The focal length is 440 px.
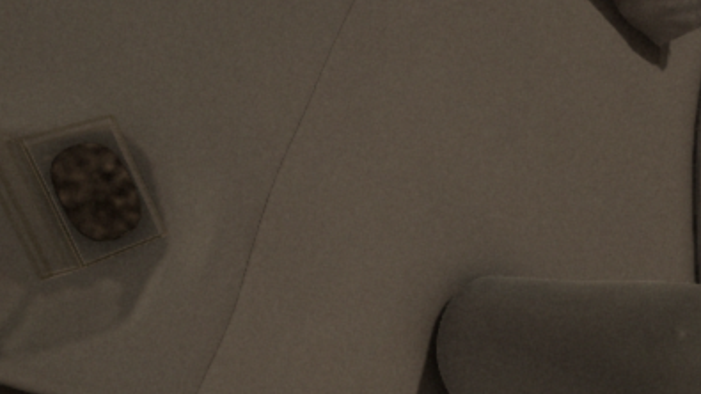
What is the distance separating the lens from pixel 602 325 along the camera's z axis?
0.140 meters

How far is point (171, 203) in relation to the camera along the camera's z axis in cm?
15.7

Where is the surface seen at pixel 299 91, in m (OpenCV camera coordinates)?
(-0.023, -0.043, 0.190)

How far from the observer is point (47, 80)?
14.5 cm

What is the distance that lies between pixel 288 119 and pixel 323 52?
0.036m

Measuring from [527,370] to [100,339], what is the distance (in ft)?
0.478

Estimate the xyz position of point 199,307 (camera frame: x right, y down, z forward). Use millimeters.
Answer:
(-56, 41, 156)

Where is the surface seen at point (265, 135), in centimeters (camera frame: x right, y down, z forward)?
(-3.5, -2.3, 17.9)

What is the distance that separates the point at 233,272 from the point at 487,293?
108mm

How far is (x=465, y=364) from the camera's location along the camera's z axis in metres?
0.180

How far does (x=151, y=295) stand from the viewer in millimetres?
149

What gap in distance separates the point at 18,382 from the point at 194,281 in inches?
2.33

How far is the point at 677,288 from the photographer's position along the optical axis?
13.9 centimetres

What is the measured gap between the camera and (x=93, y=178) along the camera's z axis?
139mm

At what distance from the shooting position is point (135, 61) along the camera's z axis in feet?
0.524

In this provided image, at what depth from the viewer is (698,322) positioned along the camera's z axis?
0.404 ft

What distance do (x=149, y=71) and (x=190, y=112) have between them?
0.76 inches
